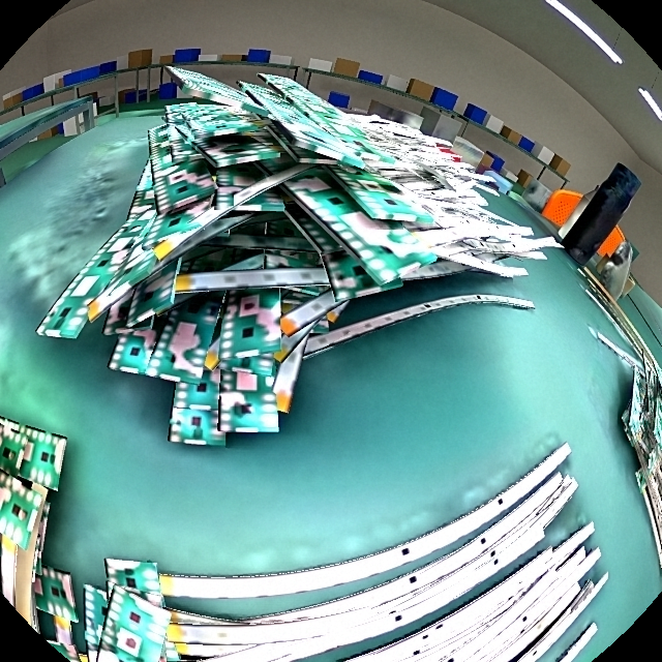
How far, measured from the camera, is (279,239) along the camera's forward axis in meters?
0.118

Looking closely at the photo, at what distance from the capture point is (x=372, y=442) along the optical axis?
124mm

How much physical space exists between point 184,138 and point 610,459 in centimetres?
35.3

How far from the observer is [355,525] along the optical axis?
99mm

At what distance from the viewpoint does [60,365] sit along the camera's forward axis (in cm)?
10.2

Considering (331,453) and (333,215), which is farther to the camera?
(331,453)

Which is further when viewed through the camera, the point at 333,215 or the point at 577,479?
the point at 577,479

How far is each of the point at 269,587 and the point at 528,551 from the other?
132 mm

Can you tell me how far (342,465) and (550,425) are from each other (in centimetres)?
15.0

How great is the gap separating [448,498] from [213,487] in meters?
0.104

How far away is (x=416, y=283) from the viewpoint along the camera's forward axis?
0.201 metres

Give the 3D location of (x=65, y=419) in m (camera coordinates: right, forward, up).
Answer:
(-0.122, 0.090, -0.041)

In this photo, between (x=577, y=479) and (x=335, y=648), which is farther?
(x=577, y=479)

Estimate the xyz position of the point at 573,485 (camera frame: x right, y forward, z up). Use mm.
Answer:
(154, 120, -98)

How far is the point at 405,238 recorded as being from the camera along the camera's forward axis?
3.20 inches

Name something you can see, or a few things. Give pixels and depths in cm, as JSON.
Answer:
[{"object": "black flask", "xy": [582, 244], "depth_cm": 35.8}]

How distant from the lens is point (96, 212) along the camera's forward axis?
0.579 ft

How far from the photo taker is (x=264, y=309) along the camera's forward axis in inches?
4.18
